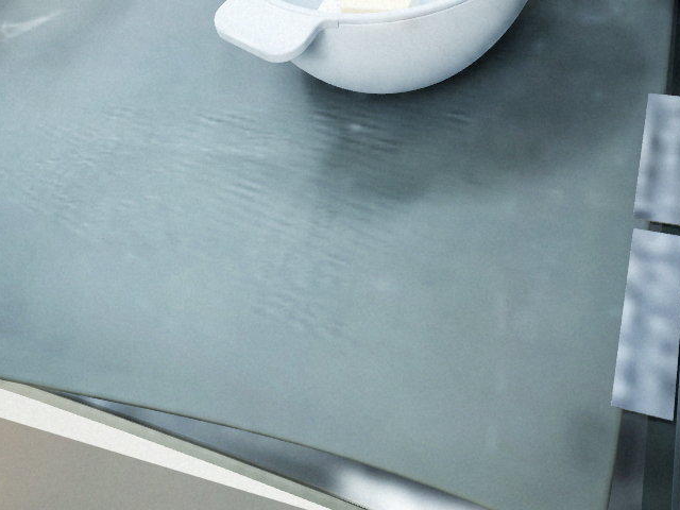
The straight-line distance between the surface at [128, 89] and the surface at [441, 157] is 14.6 centimeters.
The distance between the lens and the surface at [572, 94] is 26.5 centimeters.
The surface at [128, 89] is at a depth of 30.3 centimeters.
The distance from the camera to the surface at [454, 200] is 24.5 centimeters.
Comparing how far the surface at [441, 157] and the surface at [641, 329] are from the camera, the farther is the surface at [441, 157].
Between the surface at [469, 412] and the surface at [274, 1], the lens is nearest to the surface at [469, 412].
